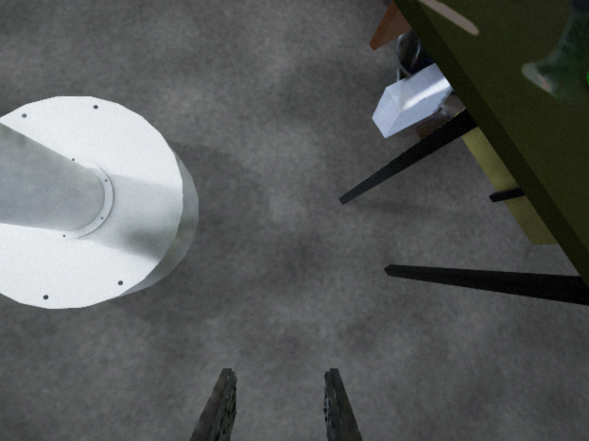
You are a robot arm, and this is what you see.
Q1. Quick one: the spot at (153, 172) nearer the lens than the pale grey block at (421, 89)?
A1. yes

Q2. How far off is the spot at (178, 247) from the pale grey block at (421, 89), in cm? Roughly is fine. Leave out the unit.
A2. 88

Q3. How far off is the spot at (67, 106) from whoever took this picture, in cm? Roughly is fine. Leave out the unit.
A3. 76

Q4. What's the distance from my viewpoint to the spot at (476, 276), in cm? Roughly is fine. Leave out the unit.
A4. 64

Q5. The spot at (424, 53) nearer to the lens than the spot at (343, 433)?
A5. no

